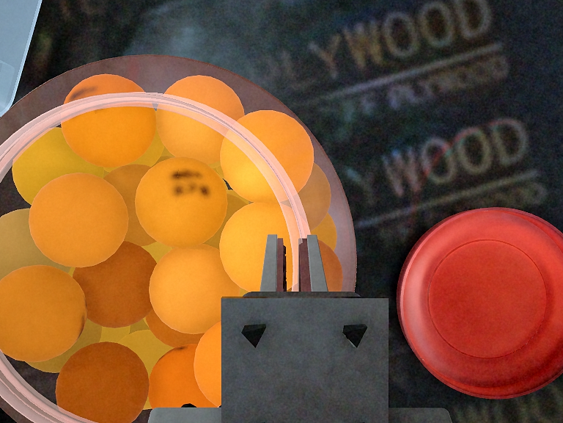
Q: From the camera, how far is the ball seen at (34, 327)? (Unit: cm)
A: Roughly 23.7 cm from the viewpoint.
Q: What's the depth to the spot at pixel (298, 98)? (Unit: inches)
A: The spot at pixel (298, 98) sits about 16.8 in away.
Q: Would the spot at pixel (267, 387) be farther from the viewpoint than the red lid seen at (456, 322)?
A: no
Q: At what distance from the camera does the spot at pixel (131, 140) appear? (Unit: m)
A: I'd say 0.253 m.
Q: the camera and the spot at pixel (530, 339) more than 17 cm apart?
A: yes
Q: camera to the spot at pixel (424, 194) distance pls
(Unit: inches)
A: It's 16.8 in away.
